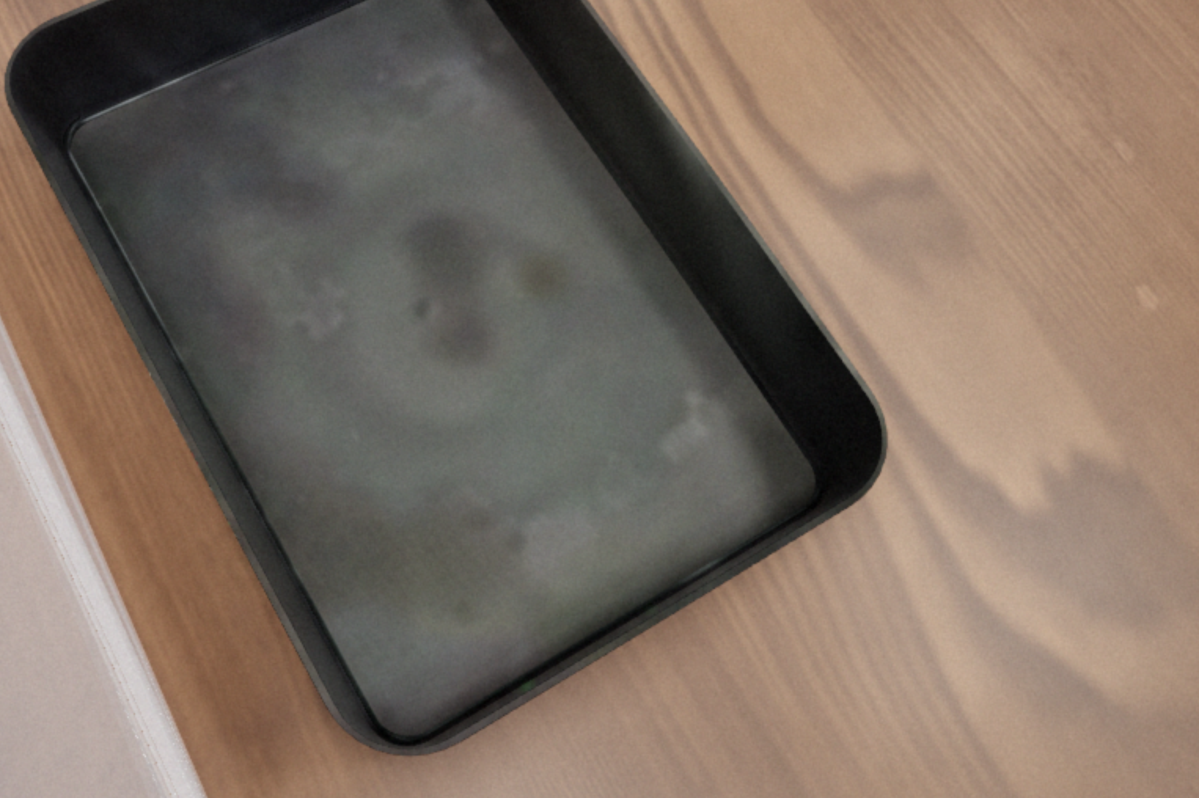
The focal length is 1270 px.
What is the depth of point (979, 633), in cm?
41.2
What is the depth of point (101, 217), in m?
0.447
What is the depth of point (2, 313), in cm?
43.7
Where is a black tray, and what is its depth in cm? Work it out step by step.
Position in the image: (450, 522)
Edge pixels: (176, 422), (695, 147)
Span in pixels = √((695 − 176)² + (422 − 147)²) = 587 px
Actual span ≈ 19.3 cm
Depth = focal length × actual span / span in pixels = 1270 × 19.3 / 587 = 41.8 cm
